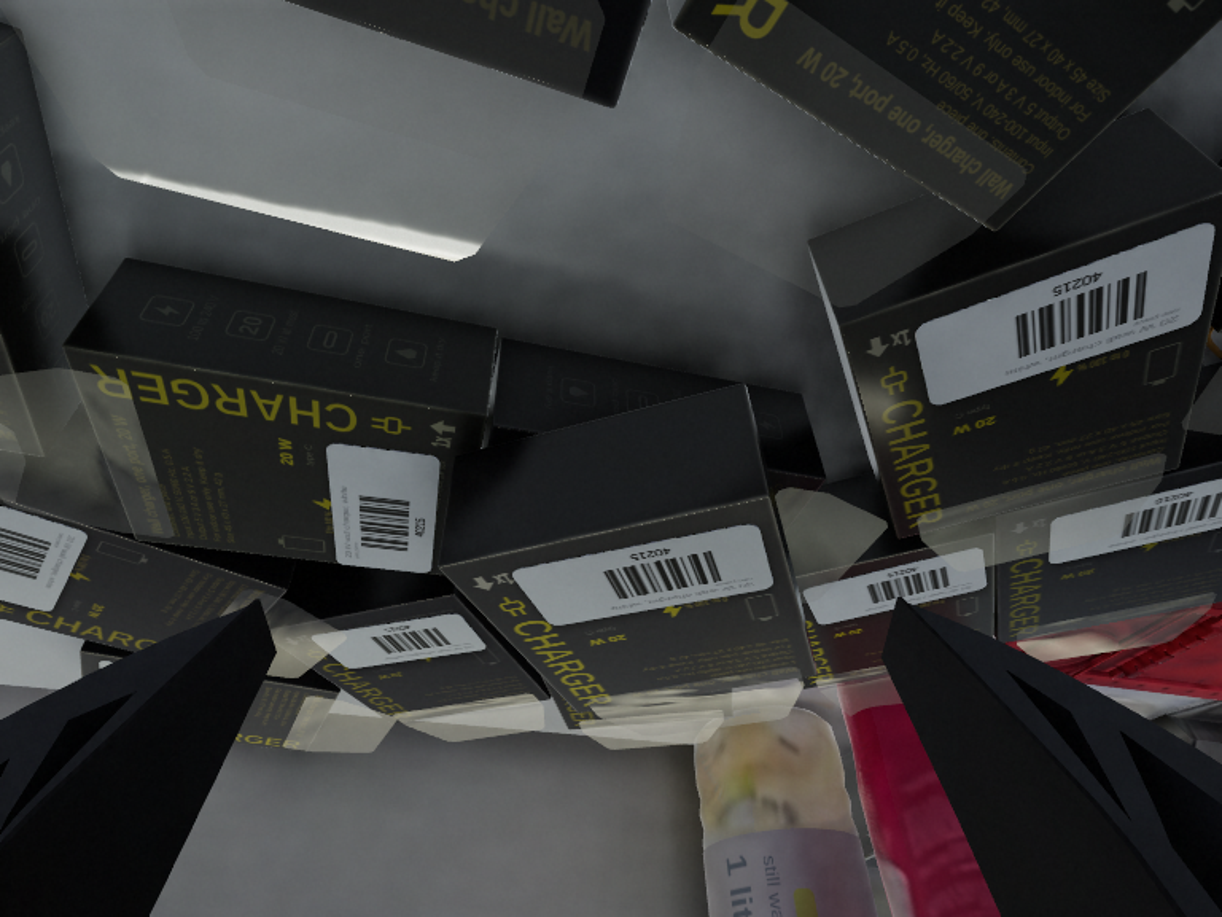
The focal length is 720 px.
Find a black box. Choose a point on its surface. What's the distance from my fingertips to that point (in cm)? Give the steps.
Where the fingertips would meet: pixel (579, 594), depth ~ 9.8 cm
Black box: pixel (619, 550), depth ~ 15.5 cm
Forward = object depth - fingertip depth = 15.5 - 9.8 = 5.7 cm
Right of the fingertips ~ 0.6 cm
Down from the fingertips ~ 0.1 cm
Total distance = sqrt(forward**2 + right**2 + down**2) = sqrt(5.7**2 + 0.6**2 + 0.1**2) = 5.7 cm
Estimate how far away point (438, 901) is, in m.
0.35
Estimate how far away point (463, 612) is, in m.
0.24
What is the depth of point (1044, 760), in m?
0.07
